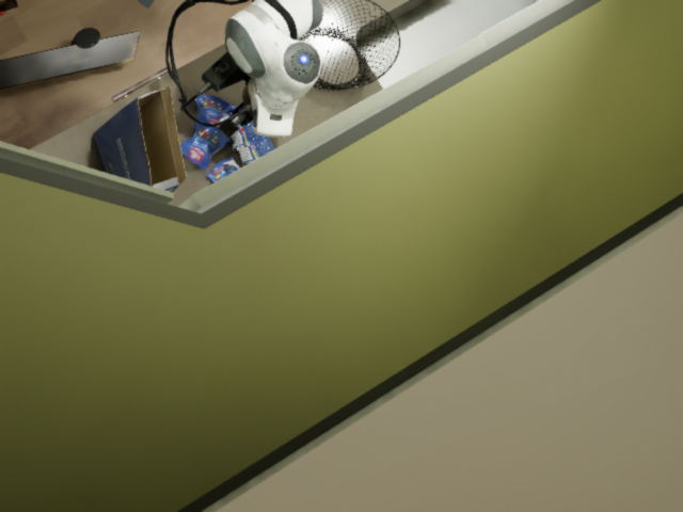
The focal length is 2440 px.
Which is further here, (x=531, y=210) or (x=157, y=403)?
(x=531, y=210)

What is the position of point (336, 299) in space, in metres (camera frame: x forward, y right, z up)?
(2.970, -0.006, -0.053)

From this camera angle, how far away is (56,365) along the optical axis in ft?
9.288

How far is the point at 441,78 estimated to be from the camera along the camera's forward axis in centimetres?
308.6

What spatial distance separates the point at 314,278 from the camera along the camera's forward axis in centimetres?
296.6

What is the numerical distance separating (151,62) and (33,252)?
260.7 cm

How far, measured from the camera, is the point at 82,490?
2.809 meters

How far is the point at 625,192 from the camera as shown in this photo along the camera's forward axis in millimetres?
3140

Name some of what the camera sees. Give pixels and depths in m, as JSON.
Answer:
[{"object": "black wire mesh basket", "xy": [314, 34], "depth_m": 4.558}]

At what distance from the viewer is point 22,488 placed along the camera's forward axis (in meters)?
2.785

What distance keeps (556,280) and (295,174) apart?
1.197ft

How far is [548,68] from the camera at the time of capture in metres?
3.142

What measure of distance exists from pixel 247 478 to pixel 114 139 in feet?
4.930

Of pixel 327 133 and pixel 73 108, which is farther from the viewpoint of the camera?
pixel 73 108

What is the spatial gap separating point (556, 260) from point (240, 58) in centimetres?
119.0

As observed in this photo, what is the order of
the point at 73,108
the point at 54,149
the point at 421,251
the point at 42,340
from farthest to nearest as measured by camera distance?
the point at 73,108, the point at 54,149, the point at 421,251, the point at 42,340

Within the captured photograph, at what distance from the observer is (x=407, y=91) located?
3.075 metres

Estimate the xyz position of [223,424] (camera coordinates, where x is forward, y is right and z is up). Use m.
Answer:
(2.885, -0.140, -0.199)
